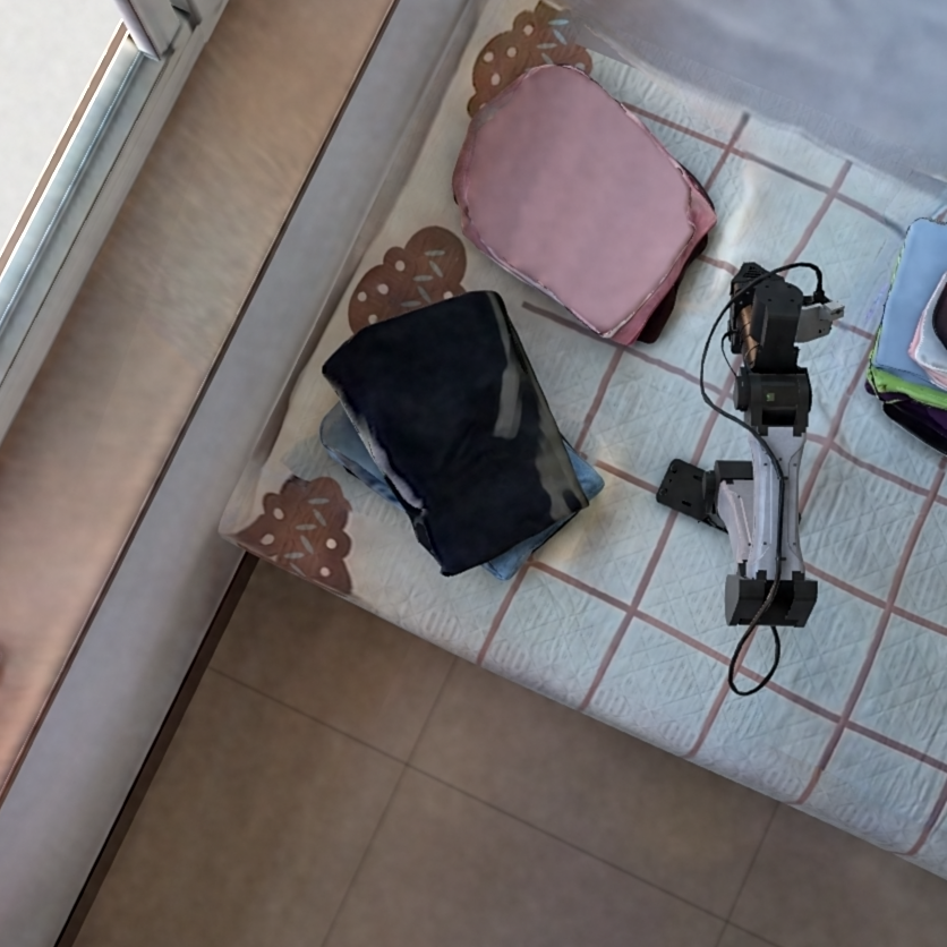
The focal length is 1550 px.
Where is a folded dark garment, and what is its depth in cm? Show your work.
Position in the image: (480, 457)
Opposite edges: (401, 313), (516, 544)
Apparent span = sqrt((516 - 401)^2 + (544 - 313)^2) = 258 px
True span ≈ 35.9 cm
Distance = focal length * true span / apparent span = 1550 * 35.9 / 258 = 215.7 cm
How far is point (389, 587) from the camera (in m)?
2.248
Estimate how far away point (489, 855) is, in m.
2.662
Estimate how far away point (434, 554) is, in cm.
213.9
